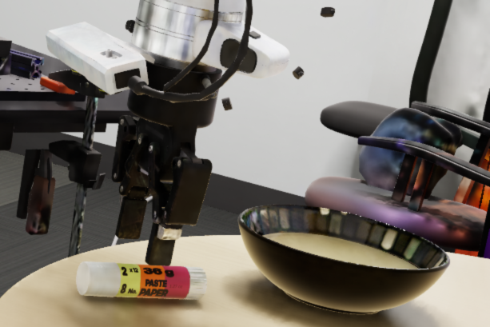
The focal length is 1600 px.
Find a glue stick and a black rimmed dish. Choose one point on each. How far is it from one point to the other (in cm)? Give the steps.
Glue stick: pixel (137, 281), depth ≈ 137.1 cm
Black rimmed dish: pixel (347, 247), depth ≈ 157.4 cm
Difference across the image ≈ 20.2 cm
Depth difference = 157.4 - 137.1 = 20.3 cm
Straight-line distance = sqrt(difference across the image^2 + depth difference^2) = sqrt(20.2^2 + 20.3^2) = 28.6 cm
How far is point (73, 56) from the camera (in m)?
1.297
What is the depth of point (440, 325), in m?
1.484
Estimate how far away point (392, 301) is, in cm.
143.7
